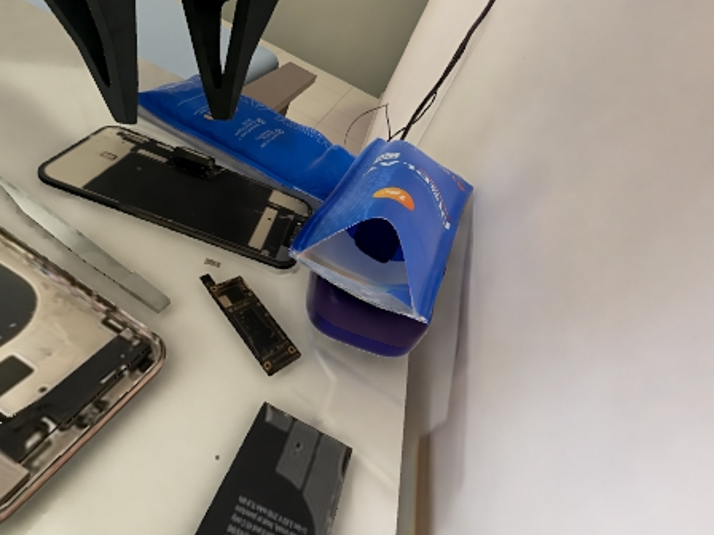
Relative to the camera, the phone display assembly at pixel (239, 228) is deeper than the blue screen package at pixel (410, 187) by 5cm.
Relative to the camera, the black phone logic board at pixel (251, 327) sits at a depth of 19cm.
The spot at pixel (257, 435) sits 16cm from the camera.
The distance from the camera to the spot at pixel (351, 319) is 19cm.
